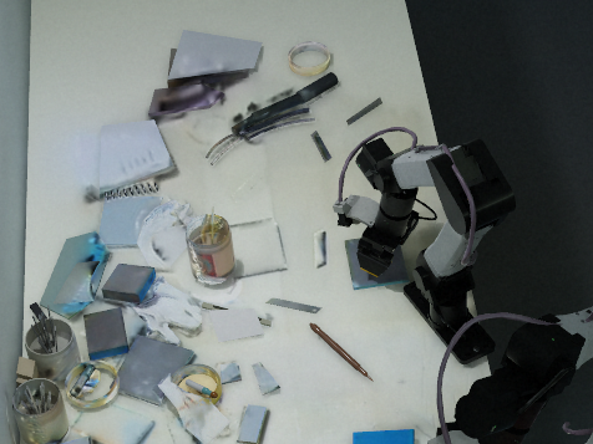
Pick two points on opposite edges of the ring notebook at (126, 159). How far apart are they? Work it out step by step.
True span ≈ 13.4 cm
Opposite edges: (99, 163), (169, 155)
Span in the image = √((169 - 99)² + (163 - 155)²) = 70 px
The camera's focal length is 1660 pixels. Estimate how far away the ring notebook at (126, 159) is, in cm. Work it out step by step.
Distance = focal length × true span / span in the image = 1660 × 13.4 / 70 = 317.8 cm
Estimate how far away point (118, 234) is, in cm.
305.0
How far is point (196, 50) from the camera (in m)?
3.372
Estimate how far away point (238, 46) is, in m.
3.369
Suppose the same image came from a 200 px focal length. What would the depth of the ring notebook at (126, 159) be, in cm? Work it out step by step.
Distance = focal length × true span / span in the image = 200 × 13.4 / 70 = 38.3 cm
